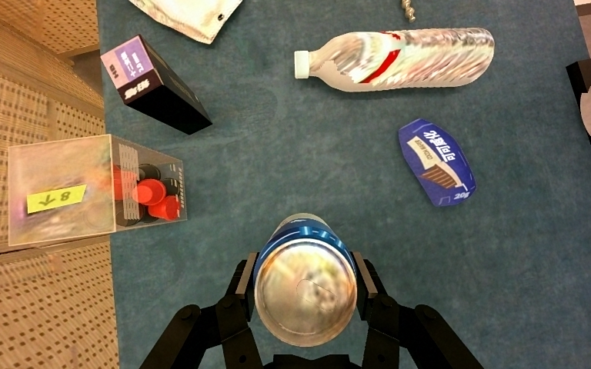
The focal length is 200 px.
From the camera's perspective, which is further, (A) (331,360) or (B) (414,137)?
(B) (414,137)

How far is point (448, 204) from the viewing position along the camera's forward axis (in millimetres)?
258

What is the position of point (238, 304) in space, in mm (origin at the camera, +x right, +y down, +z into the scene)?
(-29, 61, 101)

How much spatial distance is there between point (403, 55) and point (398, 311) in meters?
0.26

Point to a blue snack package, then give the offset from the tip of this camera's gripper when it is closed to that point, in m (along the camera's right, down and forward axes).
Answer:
(451, 164), offset (0.193, -0.082, 0.106)

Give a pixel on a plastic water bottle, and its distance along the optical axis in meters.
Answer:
(372, 55), 0.224 meters

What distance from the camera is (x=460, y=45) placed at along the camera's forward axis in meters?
0.22

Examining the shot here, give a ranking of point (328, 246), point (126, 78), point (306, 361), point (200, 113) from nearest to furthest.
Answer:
point (306, 361), point (328, 246), point (126, 78), point (200, 113)

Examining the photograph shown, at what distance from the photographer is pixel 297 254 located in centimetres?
11.3

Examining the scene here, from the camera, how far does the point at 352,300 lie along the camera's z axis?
109mm

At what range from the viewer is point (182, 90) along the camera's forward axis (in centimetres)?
22.1

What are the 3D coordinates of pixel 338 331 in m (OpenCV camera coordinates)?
(0.023, 0.079, 0.105)

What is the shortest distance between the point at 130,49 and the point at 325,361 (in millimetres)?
266

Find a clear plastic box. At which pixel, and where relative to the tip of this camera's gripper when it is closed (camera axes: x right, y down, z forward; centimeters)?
(129, 197), offset (-15.4, -4.5, 3.0)

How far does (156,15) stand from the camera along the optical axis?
27.5 centimetres

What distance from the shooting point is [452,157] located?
253mm

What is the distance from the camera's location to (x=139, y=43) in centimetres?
17.6

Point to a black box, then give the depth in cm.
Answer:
(143,78), 17.3 cm

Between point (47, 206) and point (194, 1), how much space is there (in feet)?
0.96

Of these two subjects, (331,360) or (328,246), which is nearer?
(331,360)

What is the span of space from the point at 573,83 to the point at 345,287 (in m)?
0.46
